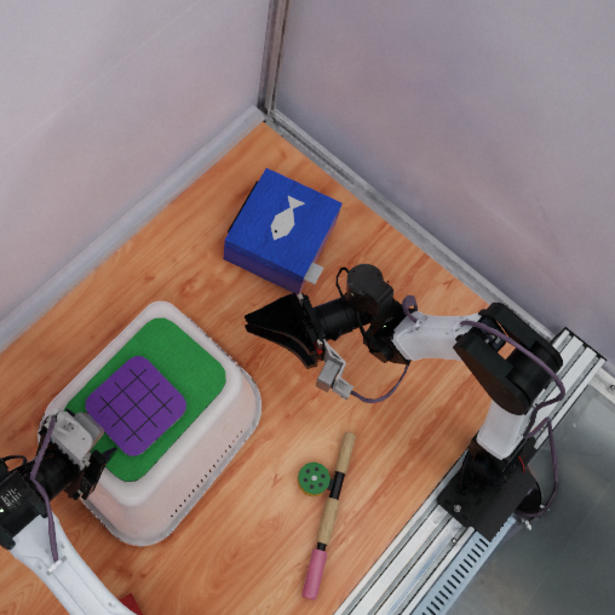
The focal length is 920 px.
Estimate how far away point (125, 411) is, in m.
1.39
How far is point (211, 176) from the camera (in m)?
1.79
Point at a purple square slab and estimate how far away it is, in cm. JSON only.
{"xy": [151, 406], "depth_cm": 139.0}
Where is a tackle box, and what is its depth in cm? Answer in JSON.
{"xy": [274, 249], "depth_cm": 162.9}
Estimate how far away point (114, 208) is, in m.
1.69
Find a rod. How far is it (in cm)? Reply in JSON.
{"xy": [311, 480], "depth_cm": 151.8}
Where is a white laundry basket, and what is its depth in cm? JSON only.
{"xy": [138, 515], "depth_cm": 138.2}
